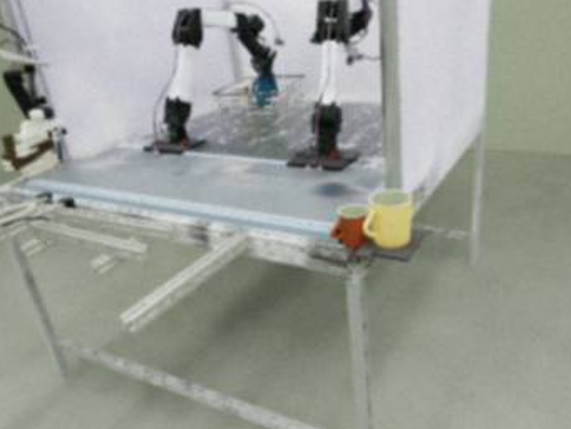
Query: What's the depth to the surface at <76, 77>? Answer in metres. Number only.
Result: 1.81
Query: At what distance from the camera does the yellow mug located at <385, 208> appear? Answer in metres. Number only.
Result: 0.90
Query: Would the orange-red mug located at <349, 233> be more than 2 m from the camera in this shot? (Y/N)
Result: N.
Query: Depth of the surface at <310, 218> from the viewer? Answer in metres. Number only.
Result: 1.11
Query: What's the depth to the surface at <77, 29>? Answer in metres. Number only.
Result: 1.79
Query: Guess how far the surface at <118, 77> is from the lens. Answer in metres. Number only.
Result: 1.95
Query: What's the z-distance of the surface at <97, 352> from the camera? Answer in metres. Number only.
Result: 1.76
